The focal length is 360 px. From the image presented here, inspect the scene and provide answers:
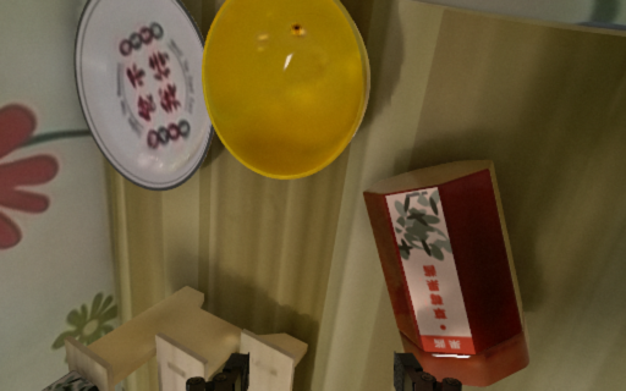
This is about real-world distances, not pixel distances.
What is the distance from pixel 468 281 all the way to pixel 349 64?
155mm

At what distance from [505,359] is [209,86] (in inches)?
9.72

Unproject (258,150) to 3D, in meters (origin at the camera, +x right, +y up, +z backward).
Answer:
(-0.040, 0.033, -0.265)

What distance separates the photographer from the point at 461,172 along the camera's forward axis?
0.620 feet

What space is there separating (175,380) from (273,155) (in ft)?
0.688

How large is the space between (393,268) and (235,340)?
19.6 centimetres

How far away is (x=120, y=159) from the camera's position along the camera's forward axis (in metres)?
0.360

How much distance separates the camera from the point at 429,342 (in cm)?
19.7

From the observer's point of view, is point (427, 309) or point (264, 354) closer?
point (427, 309)

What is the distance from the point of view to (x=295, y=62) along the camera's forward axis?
268mm

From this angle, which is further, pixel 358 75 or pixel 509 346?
pixel 358 75

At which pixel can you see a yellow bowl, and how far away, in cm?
[273, 116], 28.0 cm

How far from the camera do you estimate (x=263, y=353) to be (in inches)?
12.17

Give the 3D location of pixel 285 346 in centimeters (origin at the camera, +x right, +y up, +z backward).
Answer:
(-2.5, -13.9, -33.3)

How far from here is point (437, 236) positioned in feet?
0.593

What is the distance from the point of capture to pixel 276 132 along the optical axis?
0.277 meters

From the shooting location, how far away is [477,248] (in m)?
0.182

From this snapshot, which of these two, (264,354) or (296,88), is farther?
(264,354)
